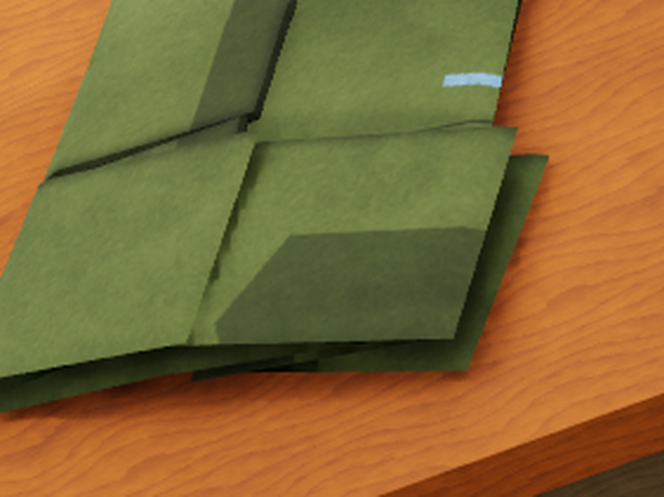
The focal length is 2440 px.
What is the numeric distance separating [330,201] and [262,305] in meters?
0.041

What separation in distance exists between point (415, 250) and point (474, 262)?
0.018 meters

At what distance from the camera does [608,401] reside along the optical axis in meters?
0.627

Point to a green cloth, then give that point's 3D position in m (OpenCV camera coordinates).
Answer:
(182, 187), at (-0.044, -0.018, 0.722)

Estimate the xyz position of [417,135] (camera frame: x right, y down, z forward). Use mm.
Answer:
(25, -33, 705)

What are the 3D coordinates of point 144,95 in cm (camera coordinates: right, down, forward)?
(-6.1, -5.0, 79.0)

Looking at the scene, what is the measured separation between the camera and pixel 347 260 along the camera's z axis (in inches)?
26.68

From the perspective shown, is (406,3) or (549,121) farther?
(406,3)

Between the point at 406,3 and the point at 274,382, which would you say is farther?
the point at 406,3

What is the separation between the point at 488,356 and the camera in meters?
0.656

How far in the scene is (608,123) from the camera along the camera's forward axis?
0.701m

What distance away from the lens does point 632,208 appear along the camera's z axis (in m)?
0.673

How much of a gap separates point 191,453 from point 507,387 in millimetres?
94

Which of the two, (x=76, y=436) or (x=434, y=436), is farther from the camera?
(x=76, y=436)

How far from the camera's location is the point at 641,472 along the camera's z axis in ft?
2.194

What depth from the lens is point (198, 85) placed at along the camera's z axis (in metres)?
0.779

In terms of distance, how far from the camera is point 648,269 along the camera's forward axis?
25.74 inches

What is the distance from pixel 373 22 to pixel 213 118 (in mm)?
59
